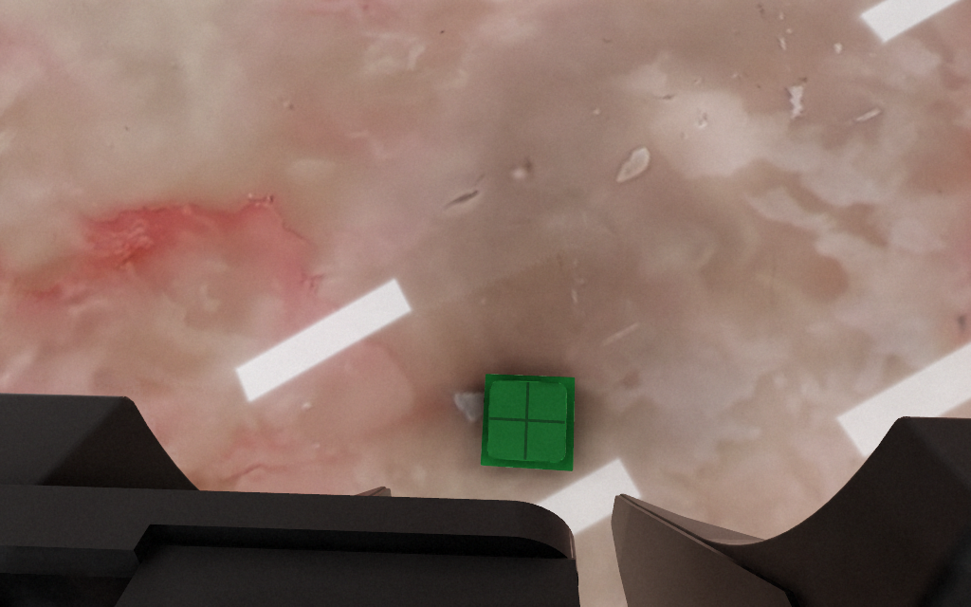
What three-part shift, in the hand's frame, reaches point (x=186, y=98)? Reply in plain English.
15.6 cm to the left, 7.0 cm up and 17.7 cm forward in the hand's frame.
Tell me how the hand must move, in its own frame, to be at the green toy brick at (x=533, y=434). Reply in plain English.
The fingertips will meet the green toy brick at (x=533, y=434) after a gripper-frame move of 1.0 cm to the right, 1.0 cm down and 3.8 cm forward.
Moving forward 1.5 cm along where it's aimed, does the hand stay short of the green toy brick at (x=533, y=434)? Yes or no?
Yes
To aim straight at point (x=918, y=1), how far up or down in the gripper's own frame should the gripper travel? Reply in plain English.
11.3 cm up.
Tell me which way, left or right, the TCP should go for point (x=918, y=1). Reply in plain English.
Right.
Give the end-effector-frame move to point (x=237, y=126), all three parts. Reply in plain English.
12.7 cm to the left, 6.0 cm up and 16.3 cm forward, relative to the hand.
